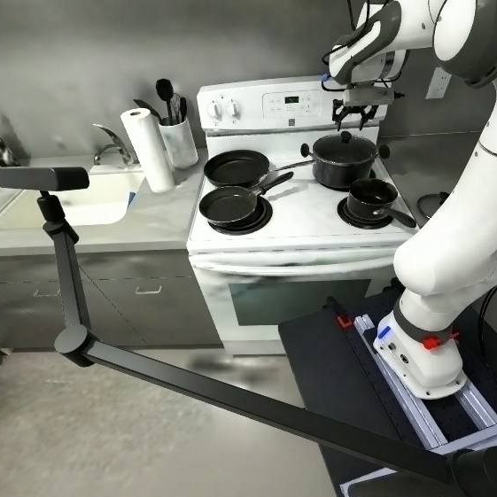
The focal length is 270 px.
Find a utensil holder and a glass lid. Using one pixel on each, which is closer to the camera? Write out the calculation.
Utensil holder: pixel (178, 135), depth ≈ 111.3 cm
Glass lid: pixel (345, 143), depth ≈ 98.7 cm
Compare the depths: 98.7 < 111.3
Answer: glass lid
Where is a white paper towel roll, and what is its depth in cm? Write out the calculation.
Position in the image: (154, 151)
Edges: (137, 155), (161, 146)
Span in pixels = √((161 − 137)² + (155 − 146)²) = 26 px
Physical span ≈ 9.3 cm
Depth = focal length × physical span ÷ span in pixels = 270 × 9.3 ÷ 26 = 96.6 cm
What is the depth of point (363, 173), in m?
0.99
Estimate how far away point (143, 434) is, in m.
1.33
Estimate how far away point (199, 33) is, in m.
1.01
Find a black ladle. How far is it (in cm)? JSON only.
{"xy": [161, 87], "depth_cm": 103.2}
